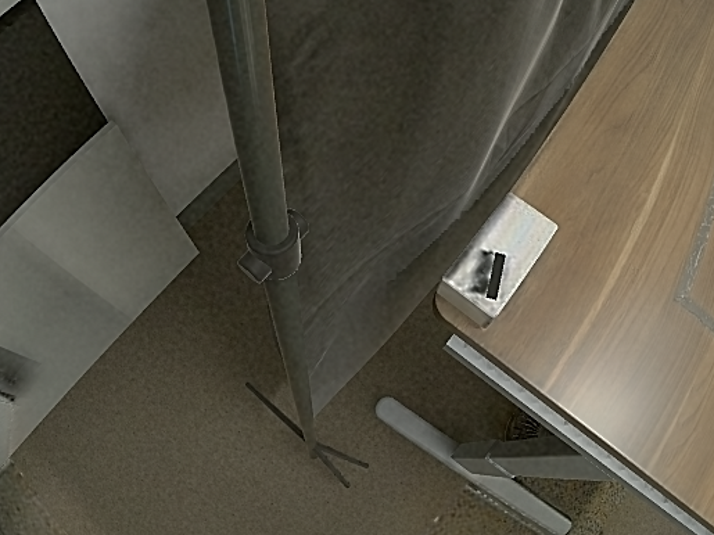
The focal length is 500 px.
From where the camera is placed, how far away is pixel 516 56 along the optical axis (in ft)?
1.279

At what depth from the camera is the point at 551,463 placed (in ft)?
2.198

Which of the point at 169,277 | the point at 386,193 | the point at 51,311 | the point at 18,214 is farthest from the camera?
the point at 169,277

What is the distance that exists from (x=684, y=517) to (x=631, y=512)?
95.7 centimetres

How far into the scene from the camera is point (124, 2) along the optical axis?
0.805 meters

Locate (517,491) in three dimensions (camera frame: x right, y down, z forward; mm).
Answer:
(446, 617, 1242)

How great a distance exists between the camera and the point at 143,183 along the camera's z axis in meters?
1.079

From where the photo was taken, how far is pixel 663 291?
1.861 ft

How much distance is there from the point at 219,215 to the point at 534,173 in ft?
3.773

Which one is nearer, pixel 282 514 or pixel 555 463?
pixel 555 463

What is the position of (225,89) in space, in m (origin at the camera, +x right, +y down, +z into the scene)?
(-0.047, -0.064, 0.169)

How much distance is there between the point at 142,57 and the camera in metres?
0.944

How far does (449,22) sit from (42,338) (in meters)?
1.220

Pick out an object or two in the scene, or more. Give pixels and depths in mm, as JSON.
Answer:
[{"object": "white power outlet box", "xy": [505, 237], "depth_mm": 539}]

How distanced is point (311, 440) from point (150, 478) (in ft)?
2.265

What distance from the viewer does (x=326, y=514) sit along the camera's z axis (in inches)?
49.01

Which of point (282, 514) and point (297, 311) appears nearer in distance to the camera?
point (297, 311)

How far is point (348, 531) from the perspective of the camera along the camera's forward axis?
4.034 ft
